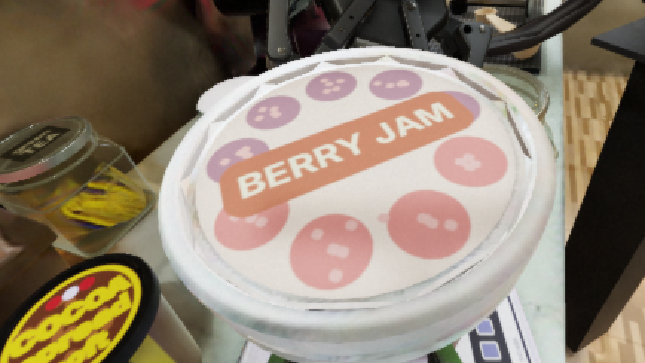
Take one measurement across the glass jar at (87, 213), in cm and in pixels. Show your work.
Actual span ≈ 11.1 cm
Edge pixels: (54, 166), (112, 248)
Span in pixels = √((112 - 54)² + (248 - 166)²) = 100 px
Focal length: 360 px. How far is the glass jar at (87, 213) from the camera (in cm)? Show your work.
Distance from the camera = focal length · actual span / span in pixels = 360 · 11.1 / 100 = 40.0 cm
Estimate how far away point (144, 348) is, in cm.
22.3
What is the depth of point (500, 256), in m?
0.086
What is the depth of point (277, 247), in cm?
10.1
